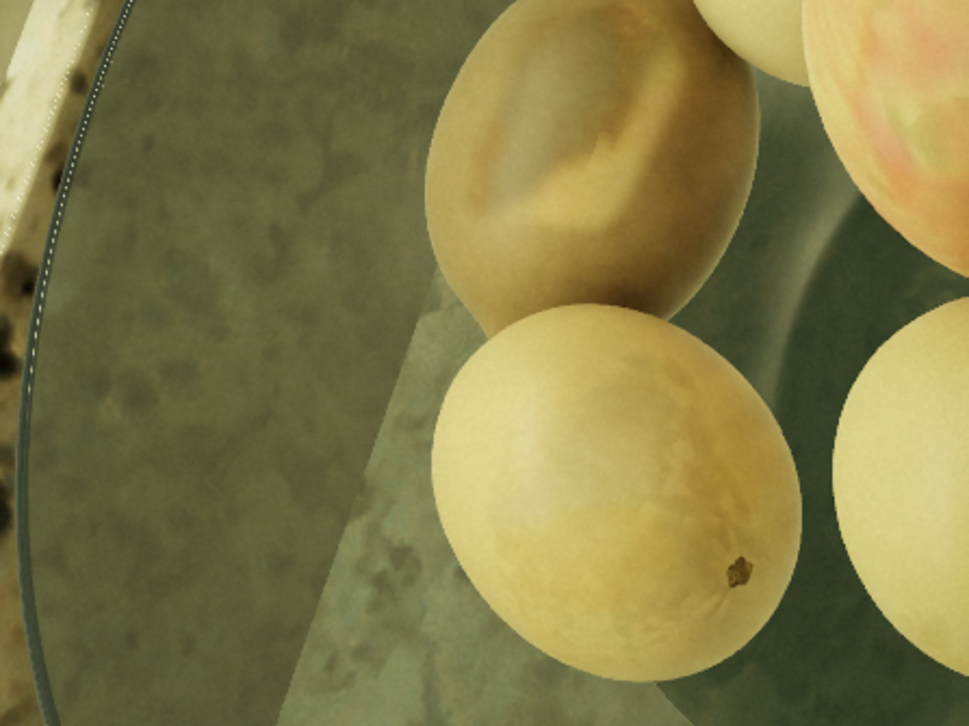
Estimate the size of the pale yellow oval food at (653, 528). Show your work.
Actual size ≈ 6.5 cm
Opposite edges: (476, 351), (758, 632)
Apparent size = √((758 - 476)² + (632 - 351)²) = 398 px
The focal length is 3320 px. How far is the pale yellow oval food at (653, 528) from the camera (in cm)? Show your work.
Depth = focal length × actual size / apparent size = 3320 × 6.5 / 398 = 54.2 cm
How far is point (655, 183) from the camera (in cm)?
56.5
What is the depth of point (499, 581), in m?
0.54
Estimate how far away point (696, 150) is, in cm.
56.9
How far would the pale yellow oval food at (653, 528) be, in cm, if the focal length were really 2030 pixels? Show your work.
Depth = focal length × actual size / apparent size = 2030 × 6.5 / 398 = 33.2 cm
